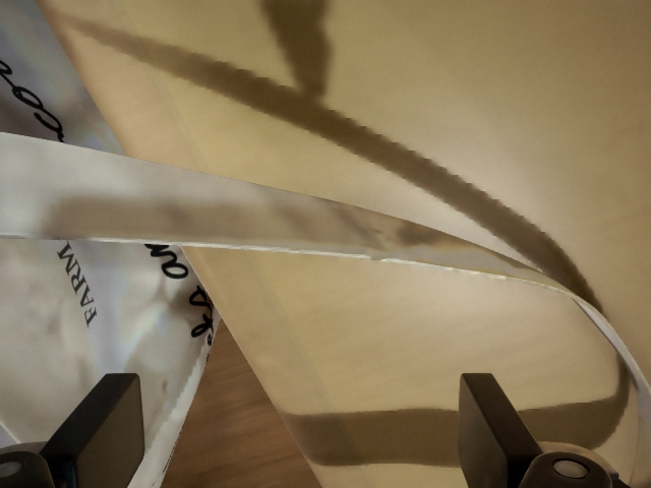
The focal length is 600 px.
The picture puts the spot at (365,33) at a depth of 20 cm.
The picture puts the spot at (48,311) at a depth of 23 cm.
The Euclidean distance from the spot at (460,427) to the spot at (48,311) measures 16 cm.
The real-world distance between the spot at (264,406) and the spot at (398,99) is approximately 116 cm.
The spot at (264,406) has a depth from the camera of 129 cm.
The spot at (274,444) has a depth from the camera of 134 cm.
